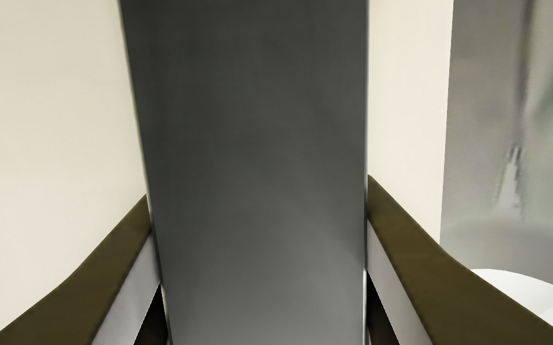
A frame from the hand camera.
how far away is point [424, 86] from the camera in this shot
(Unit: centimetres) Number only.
12.5
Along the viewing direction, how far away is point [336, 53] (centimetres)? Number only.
8.5
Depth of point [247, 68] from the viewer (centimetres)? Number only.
8.5
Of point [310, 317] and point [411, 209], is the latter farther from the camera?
yes
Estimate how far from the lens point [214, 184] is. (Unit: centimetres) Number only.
9.2
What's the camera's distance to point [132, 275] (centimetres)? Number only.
8.6
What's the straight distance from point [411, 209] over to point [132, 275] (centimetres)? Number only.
6.8
